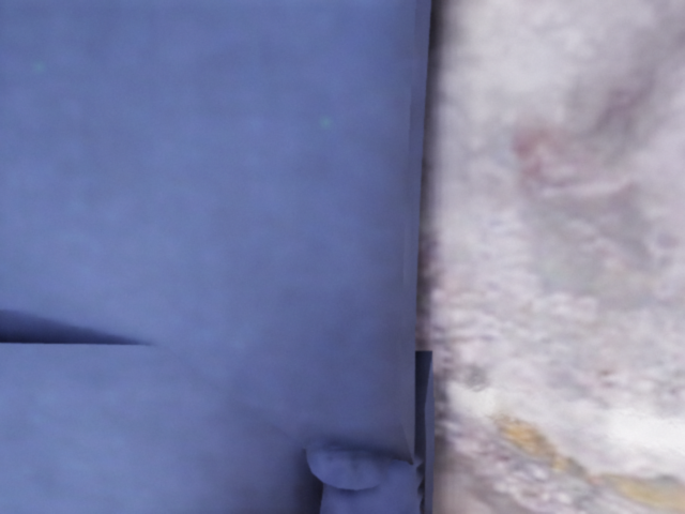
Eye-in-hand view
Question: Checking: how far is the surface at (411,449) from my camera right now? Give it in centimeters. No need to be exact.
Answer: 8cm

Question: distance camera the surface at (186,270)
Give it in centimeters. No need to be exact.
Answer: 8cm

Question: Which has more distance from the camera: the surface at (471,485) or the surface at (389,126)?
Answer: the surface at (471,485)

Question: Let me know the depth of the surface at (15,191). Give it in centimeters. No need to be exact.
Answer: 8cm

Question: How much distance separates the camera from the surface at (450,482)? Give it in centimeters. No need to be exact.
Answer: 9cm

